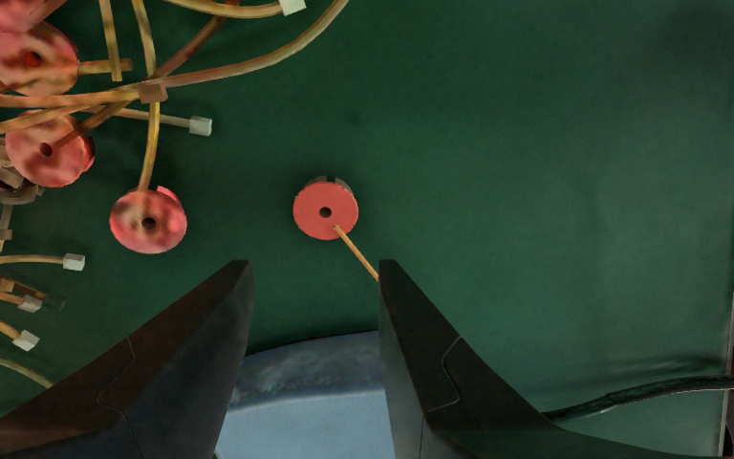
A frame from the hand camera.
### Say whether pixel 197,298 sits closer to the lens than pixel 636,110 does. Yes or no?
Yes

### How do pixel 518,347 and pixel 12,191 compare, which is closer to the camera?
Pixel 12,191

### Estimate depth: pixel 120,444.
6.2 centimeters

### Quick one: depth of pixel 607,251?
15.9 centimeters

### What's the distance from my viewpoint to pixel 342,157?
14.0 centimeters

### How far is pixel 197,298 located from pixel 120,444?
3.3 centimeters

